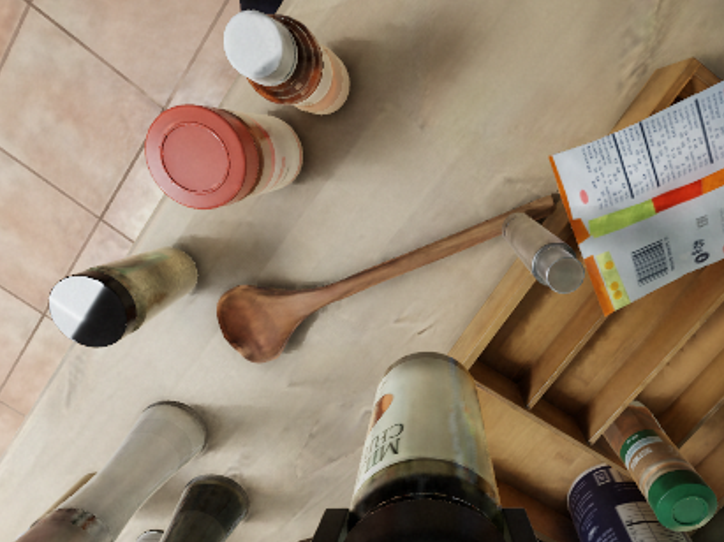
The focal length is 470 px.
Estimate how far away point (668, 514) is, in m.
0.322
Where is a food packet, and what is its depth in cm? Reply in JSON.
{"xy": [712, 152], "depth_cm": 28.8}
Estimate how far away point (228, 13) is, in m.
1.137
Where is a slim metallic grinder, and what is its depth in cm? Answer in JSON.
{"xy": [531, 245], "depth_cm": 27.3}
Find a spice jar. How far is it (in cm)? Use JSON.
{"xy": [443, 430], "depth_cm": 15.6}
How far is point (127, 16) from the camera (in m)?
1.142
